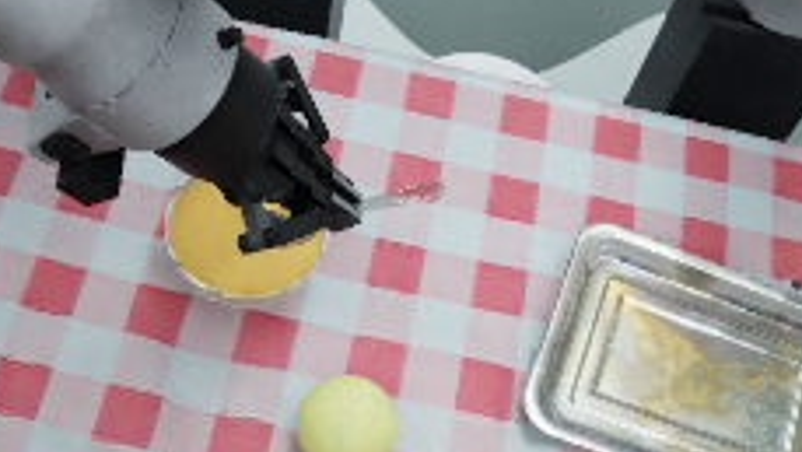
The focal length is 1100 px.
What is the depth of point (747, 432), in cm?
78.2
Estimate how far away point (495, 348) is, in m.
0.79
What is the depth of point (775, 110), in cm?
110.1
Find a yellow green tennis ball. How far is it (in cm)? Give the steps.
Pixel: (351, 404)
Opposite edges: (298, 423), (395, 423)
Size in the image = 395 - 298 = 97 px
Actual size ~ 6.3 cm
Depth = focal length * actual size / size in the image = 1100 * 6.3 / 97 = 71.4 cm
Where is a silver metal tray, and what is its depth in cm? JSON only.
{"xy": [705, 341], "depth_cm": 82.0}
